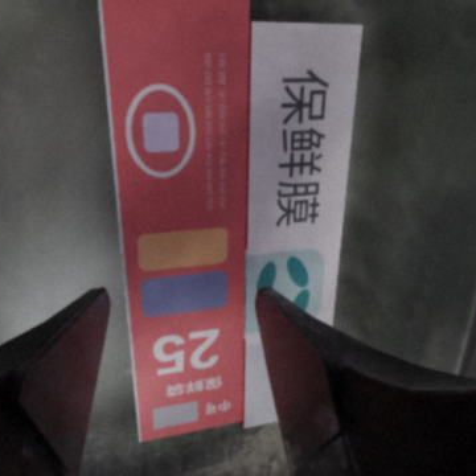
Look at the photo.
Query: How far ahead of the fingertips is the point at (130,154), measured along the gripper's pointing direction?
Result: 36 millimeters.
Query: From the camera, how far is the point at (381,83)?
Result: 181 millimeters.
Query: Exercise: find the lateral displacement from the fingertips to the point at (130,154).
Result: Left by 17 millimeters.
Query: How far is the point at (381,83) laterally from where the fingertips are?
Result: Right by 104 millimeters.
